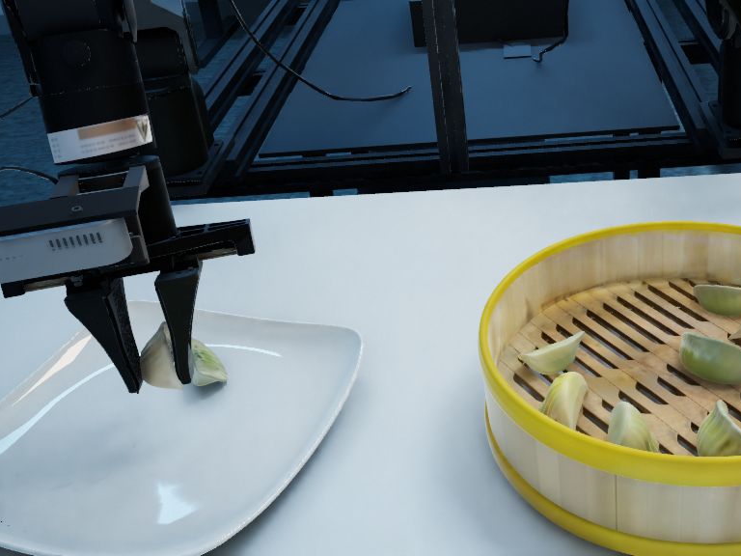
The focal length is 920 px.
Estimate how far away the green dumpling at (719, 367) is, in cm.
59.1
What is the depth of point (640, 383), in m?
0.591
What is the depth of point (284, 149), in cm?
107.7
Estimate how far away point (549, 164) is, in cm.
104.3
